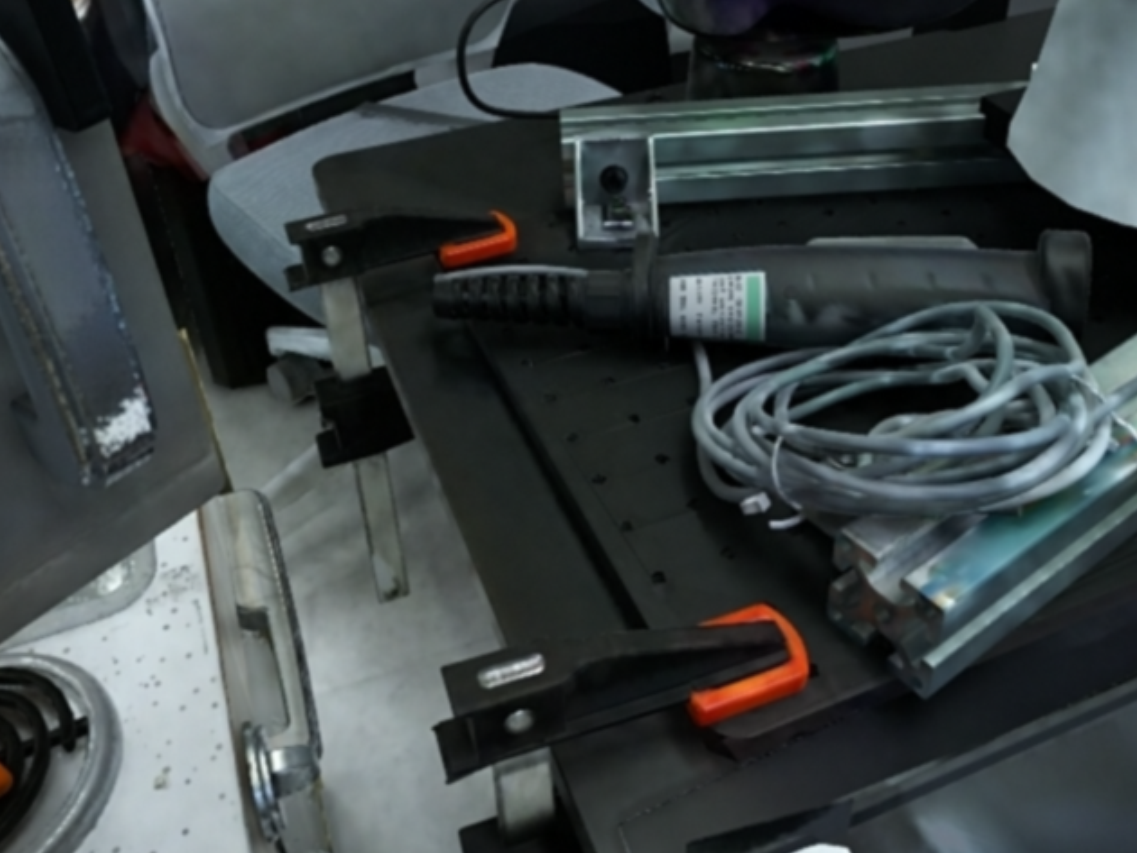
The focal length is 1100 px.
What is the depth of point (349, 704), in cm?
115.9
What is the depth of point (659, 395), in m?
0.434
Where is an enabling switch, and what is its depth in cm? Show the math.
Pixel: (769, 278)
Edges: (433, 290), (1089, 293)
Size in pixels = sqrt((1089 - 433)**2 + (293 - 290)**2) = 656 px
Real size ~ 25.6 cm
Depth = focal length * real size / size in pixels = 1100 * 25.6 / 656 = 42.9 cm
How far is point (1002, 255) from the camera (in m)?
0.430
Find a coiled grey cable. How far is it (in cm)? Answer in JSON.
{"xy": [793, 478], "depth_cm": 33.1}
